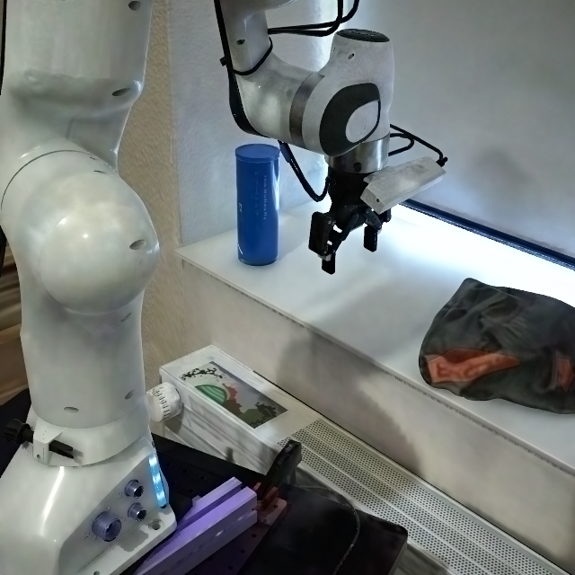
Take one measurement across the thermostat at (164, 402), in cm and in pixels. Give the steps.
Actual size ~ 6.2 cm
Edges: (157, 385), (170, 418)
Size in pixels = sqrt((170 - 157)**2 + (418 - 385)**2) = 35 px
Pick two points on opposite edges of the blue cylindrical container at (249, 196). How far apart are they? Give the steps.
Actual size ~ 7.2 cm
Edges: (237, 211), (278, 211)
Size in pixels = 278 - 237 = 41 px
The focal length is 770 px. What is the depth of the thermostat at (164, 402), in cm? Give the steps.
Distance from the camera = focal length * actual size / size in pixels = 770 * 6.2 / 35 = 136.4 cm
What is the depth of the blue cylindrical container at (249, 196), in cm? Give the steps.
Distance from the camera = focal length * actual size / size in pixels = 770 * 7.2 / 41 = 135.2 cm
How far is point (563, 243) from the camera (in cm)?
133.3
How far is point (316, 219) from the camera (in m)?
1.077
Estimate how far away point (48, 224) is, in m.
0.569
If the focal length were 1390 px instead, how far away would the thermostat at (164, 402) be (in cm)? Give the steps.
Distance from the camera = focal length * actual size / size in pixels = 1390 * 6.2 / 35 = 246.2 cm
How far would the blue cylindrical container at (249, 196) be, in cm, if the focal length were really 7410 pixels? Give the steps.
Distance from the camera = focal length * actual size / size in pixels = 7410 * 7.2 / 41 = 1301.3 cm
